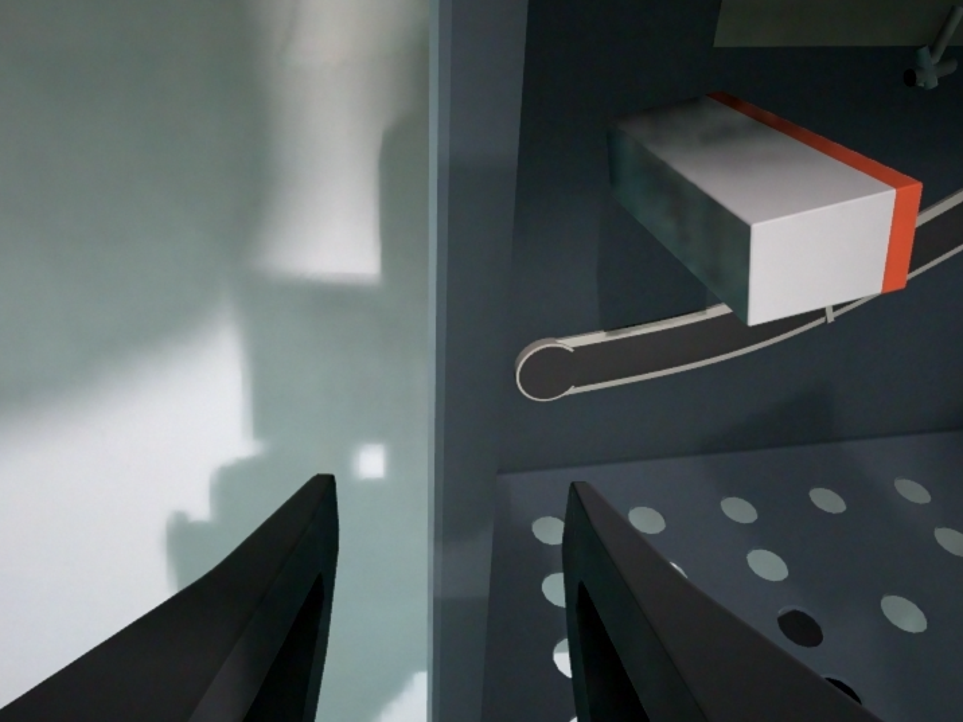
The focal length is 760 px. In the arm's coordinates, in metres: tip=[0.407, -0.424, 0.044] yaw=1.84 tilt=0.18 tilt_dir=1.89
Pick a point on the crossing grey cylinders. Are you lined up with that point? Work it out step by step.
Crossing grey cylinders: pixel (932, 62)
Where the gripper would land: (390, 261)
Error right in the picture ≈ 0.135 m
Error up in the picture ≈ 0.051 m
Picture right, in the arm's axes = (cos(yaw), sin(yaw)) = (cos(1.84), sin(1.84)) = (-0.266, 0.964)
Picture up, in the arm's axes = (-sin(yaw), cos(yaw)) = (-0.964, -0.266)
Move = error right * picture right + error up * picture up = 0.135 * (-0.266, 0.964) + 0.051 * (-0.964, -0.266) = (-0.085, 0.117) m
Goal = tip + move = (0.407, -0.424) + (-0.085, 0.117) = (0.322, -0.307) m
Distance to move = sqrt((-0.085)^2 + 0.117^2) = 0.145 m
Lined up (within 0.02 m)? 0.145 >= 0.02, so no
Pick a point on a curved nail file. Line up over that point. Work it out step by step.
Curved nail file: pixel (639, 355)
Where the gripper would land: (390, 261)
Error right in the picture ≈ 0.072 m
Error up in the picture ≈ -0.030 m
Picture right, in the arm's axes = (cos(yaw), sin(yaw)) = (cos(1.84), sin(1.84)) = (-0.266, 0.964)
Picture up, in the arm's axes = (-sin(yaw), cos(yaw)) = (-0.964, -0.266)
Move = error right * picture right + error up * picture up = 0.072 * (-0.266, 0.964) + (-0.030) * (-0.964, -0.266) = (0.010, 0.077) m
Goal = tip + move = (0.407, -0.424) + (0.010, 0.077) = (0.417, -0.347) m
Distance to move = sqrt(0.010^2 + 0.077^2) = 0.078 m
Lined up already (within 0.02 m)? 0.078 >= 0.02, so no
